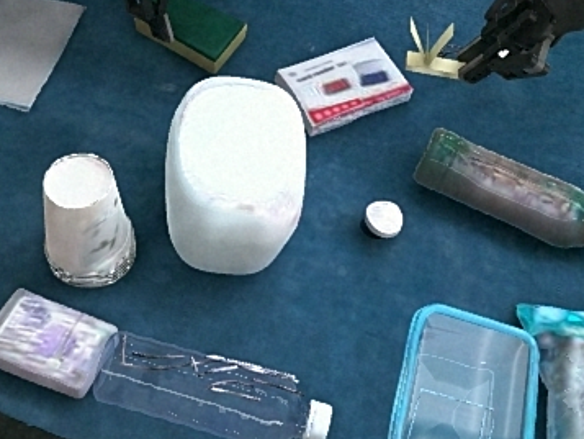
How far is the large white plastic container at (x=208, y=212) away from the clear bottle at (x=162, y=372)? Tell me briefly.

Around 5.0 inches, point to point.

Please compute the straight-line distance between point (x=292, y=148) and point (x=85, y=241). Tell me briefly.

Best guess: 7.2 inches.

How far away does the large white plastic container at (x=208, y=212) sit from the point where this was shot? Tell me briefly.

23.1 inches, roughly.

Please verify whether the lens is less than 10 inches from point (x=56, y=362). Write 1 for yes and 0 for no.

0

The clear bottle at (x=162, y=372) — depth? Answer in a sentence.

It's 23.1 inches away.

Does point (x=85, y=241) or point (x=311, y=113) sit farther from the camera? Answer in a sentence.

Point (x=311, y=113) sits farther back.

Using depth, how far is point (x=76, y=334) from point (x=56, y=362)? Tell me briefly.

About 1.0 inches, straight-line.

